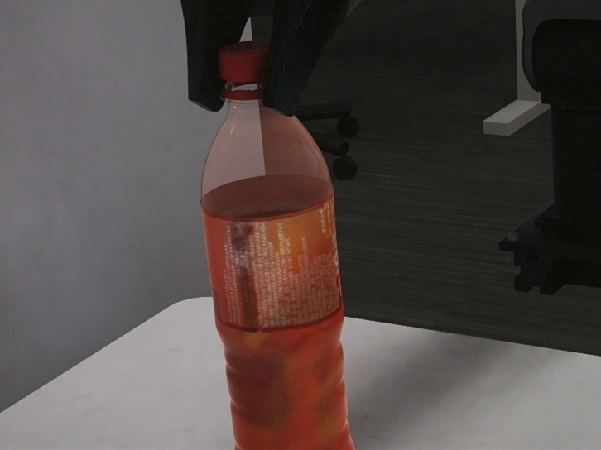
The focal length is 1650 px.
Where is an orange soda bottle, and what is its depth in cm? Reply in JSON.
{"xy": [288, 269], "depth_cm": 74.9}
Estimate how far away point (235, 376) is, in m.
0.783
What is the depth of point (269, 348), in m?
0.762
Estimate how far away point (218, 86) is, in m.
0.754
